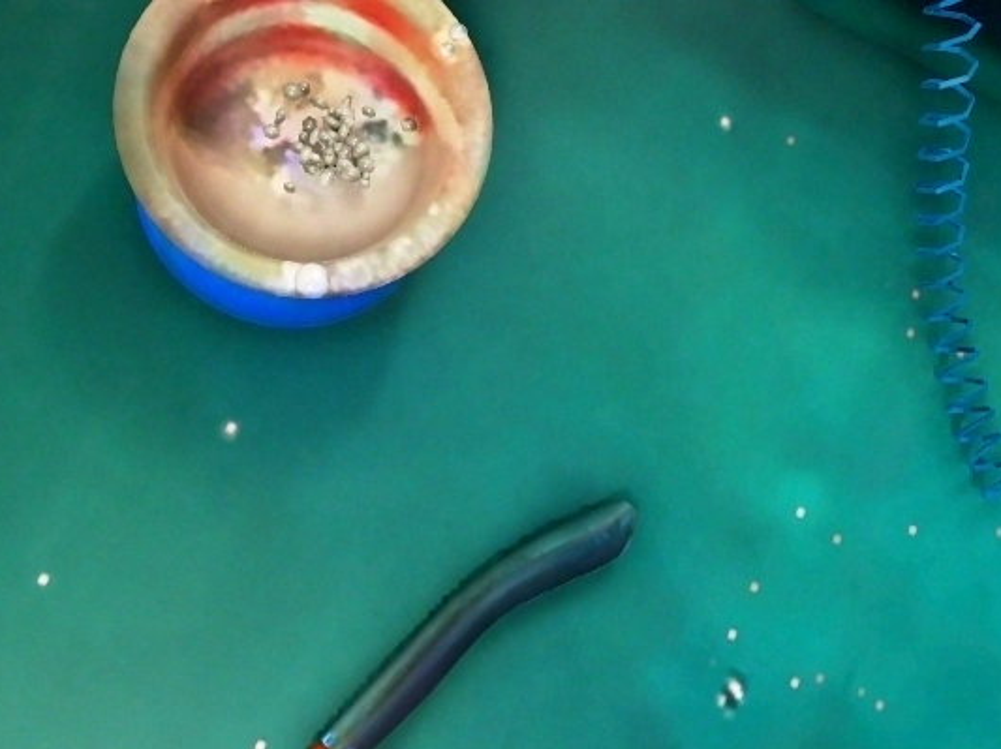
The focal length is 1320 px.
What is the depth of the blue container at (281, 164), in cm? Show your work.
Physical size ~ 8.5 cm
Opposite edges: (122, 164), (488, 164)
Size in the image = 488 - 122 = 366 px
Depth = focal length * physical size / size in the image = 1320 * 8.5 / 366 = 30.7 cm
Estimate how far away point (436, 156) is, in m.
0.329
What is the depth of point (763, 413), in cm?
37.3
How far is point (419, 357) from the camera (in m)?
0.355
